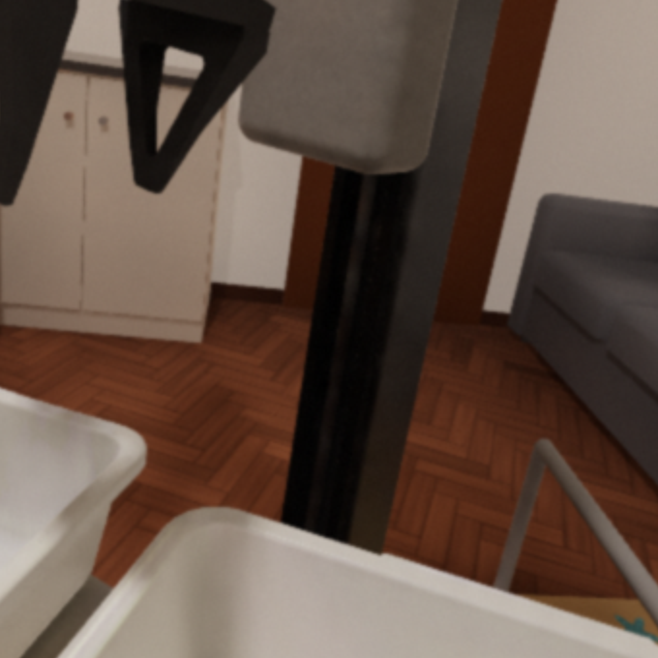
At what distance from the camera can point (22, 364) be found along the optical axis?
2.031 m

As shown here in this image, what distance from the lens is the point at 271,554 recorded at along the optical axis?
0.318 m

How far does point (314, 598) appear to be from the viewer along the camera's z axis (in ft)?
1.040

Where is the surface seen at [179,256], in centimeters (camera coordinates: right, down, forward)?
(-49.1, -24.8, 219.5)

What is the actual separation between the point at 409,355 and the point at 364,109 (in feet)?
1.077

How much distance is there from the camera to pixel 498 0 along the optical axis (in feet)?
2.112

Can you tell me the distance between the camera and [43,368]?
2029mm

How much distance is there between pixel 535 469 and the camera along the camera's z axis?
1.037 meters

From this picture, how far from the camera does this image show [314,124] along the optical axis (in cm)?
55.0

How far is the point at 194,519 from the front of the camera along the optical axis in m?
0.318

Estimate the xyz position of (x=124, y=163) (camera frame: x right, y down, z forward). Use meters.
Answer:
(-0.633, -0.522, 2.056)

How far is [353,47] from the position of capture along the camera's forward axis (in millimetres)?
510

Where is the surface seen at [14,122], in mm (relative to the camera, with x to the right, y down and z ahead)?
(-96, -64, 202)
